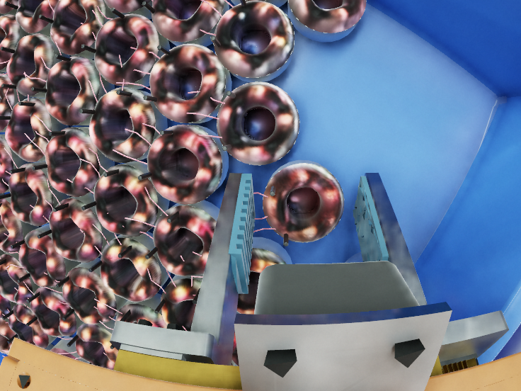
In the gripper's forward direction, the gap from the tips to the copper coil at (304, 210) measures 1.1 centimetres.
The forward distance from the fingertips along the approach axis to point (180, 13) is 5.9 centimetres.
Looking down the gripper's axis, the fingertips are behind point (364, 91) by 4.4 centimetres.
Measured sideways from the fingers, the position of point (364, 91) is 3.1 centimetres to the right.
